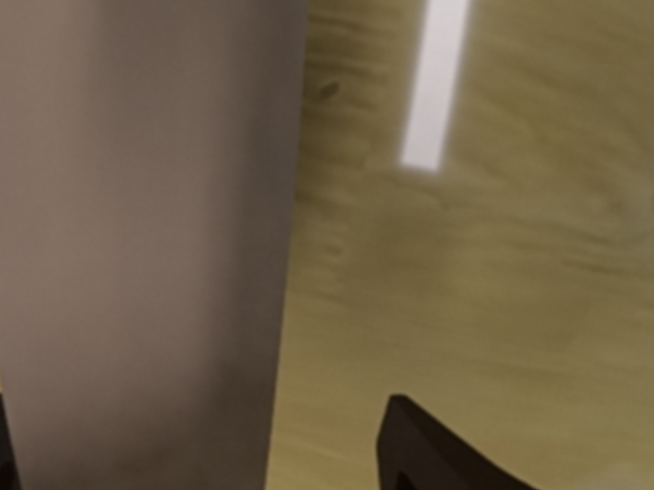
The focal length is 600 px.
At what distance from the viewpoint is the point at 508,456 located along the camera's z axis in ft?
0.82

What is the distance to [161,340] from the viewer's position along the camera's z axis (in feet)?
0.25

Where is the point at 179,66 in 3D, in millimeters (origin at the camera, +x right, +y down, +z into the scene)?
(-16, -20, 65)

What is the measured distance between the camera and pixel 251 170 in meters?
0.08

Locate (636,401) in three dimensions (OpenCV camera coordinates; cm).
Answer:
(13.5, 6.8, 23.4)

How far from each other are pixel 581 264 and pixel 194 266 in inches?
6.99

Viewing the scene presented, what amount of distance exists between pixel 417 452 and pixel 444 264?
131mm

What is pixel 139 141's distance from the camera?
0.210 ft

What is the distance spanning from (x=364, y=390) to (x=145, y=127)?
197 mm

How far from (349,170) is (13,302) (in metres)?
0.16

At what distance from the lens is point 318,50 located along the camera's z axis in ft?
0.64

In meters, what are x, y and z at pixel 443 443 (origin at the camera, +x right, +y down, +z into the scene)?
(0.018, 0.030, 0.089)

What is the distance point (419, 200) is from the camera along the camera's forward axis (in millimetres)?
211

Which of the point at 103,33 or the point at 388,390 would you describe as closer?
the point at 103,33

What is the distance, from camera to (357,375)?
0.24m

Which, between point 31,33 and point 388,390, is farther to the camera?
point 388,390

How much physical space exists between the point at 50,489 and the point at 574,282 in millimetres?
197

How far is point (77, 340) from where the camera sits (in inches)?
2.58

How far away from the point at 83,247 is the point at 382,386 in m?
0.20

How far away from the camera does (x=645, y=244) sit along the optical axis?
0.21m
